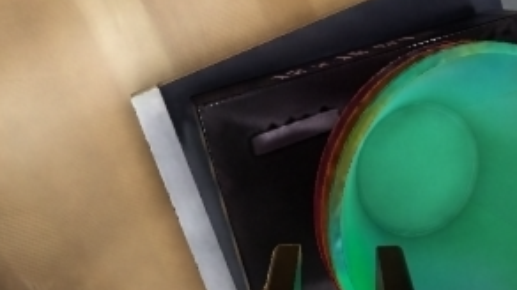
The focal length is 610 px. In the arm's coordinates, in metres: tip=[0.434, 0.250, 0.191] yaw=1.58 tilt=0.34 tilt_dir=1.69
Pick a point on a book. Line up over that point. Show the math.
Book: at (167, 145)
Spot straight below the gripper: (248, 165)
Gap right in the image ~ -0.032 m
Gap up in the image ~ 0.004 m
Image right, in the arm's axes = (cos(yaw), sin(yaw)) = (cos(1.58), sin(1.58)) = (-0.009, 1.000)
Image up, in the arm's axes = (-sin(yaw), cos(yaw)) = (-1.000, -0.009)
Move = gap right * image right + gap up * image up = -0.032 * (-0.009, 1.000) + 0.004 * (-1.000, -0.009) = (-0.004, -0.032) m
Goal = tip + move = (0.434, 0.250) + (-0.004, -0.032) = (0.430, 0.218) m
Length of the move = sqrt((-0.004)**2 + (-0.032)**2) = 0.032 m
Lined up to begin with (within 0.02 m)? 0.032 >= 0.02, so no
